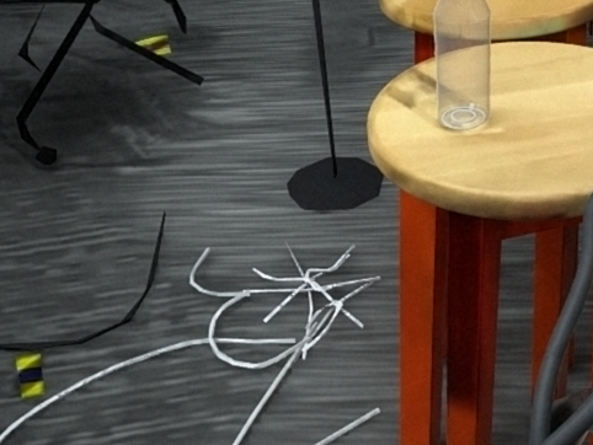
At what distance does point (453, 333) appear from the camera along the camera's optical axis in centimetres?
98.8

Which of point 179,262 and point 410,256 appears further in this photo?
point 179,262

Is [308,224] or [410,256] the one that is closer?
[410,256]

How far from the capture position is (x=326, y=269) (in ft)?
5.79

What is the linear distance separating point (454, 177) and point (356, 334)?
0.82 metres

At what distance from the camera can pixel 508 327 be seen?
5.285 ft

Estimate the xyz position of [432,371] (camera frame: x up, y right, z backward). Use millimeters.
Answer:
(-207, 189, -1258)

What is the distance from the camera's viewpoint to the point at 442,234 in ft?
3.70

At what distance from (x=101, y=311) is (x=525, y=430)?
0.83 meters

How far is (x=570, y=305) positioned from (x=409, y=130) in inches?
28.40

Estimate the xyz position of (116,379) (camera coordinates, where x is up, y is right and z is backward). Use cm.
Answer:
(-27.4, -31.3, -163.2)

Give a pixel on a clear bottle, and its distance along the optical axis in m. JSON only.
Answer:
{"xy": [471, 100], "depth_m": 0.910}

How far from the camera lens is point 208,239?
1.94m

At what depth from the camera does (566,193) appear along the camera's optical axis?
0.83m

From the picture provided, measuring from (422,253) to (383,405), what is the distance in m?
0.45

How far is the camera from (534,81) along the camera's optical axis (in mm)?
1003

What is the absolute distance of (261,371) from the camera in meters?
1.60
